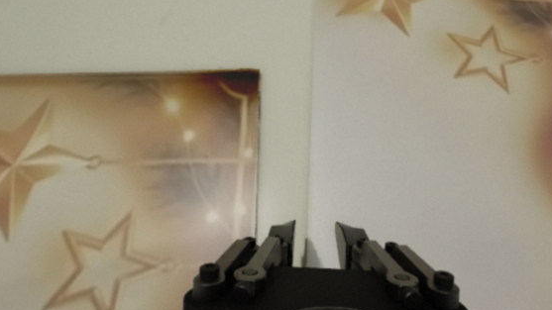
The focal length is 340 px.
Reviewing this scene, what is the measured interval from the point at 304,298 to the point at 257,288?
0.016m

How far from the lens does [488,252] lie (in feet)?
0.806

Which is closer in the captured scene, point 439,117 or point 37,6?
point 439,117

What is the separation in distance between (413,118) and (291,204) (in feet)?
0.422

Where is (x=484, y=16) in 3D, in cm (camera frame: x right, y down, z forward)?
(21.3, -14.1, 31.5)

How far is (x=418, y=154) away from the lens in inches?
10.80

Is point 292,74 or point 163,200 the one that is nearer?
point 163,200

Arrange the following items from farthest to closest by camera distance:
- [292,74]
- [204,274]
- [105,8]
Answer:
[105,8] > [292,74] > [204,274]

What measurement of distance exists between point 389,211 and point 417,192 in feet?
0.091

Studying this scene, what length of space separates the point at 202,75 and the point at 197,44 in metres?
0.041

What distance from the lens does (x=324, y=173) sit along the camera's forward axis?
276 millimetres

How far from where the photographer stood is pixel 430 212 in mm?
258

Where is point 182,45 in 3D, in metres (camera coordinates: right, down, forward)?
(-0.087, -0.107, 0.331)

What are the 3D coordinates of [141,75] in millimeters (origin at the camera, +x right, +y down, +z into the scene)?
(-118, -73, 317)

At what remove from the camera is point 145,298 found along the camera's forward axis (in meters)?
0.255

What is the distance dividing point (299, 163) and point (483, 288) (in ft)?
0.530

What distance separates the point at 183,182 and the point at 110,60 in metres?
0.146

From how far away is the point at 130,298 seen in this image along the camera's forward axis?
256 millimetres

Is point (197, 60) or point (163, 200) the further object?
point (197, 60)

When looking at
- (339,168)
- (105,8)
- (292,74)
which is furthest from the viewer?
(105,8)

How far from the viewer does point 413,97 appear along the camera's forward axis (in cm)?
29.1

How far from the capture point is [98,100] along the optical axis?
1.022 feet

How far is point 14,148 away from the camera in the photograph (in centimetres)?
30.2
